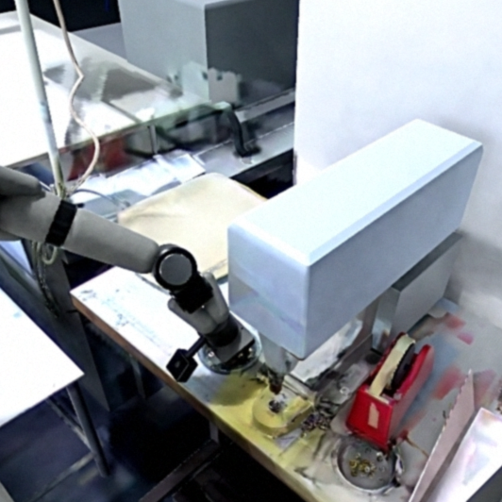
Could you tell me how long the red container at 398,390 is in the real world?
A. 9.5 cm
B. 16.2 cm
B
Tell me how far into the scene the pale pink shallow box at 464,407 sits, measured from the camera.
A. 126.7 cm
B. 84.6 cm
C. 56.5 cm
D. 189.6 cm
B
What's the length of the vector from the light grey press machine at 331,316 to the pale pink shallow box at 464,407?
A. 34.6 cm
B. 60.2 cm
A
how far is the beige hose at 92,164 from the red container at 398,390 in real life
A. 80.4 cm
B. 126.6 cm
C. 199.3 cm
A
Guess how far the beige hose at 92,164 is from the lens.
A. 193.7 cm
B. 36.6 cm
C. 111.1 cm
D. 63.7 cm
C
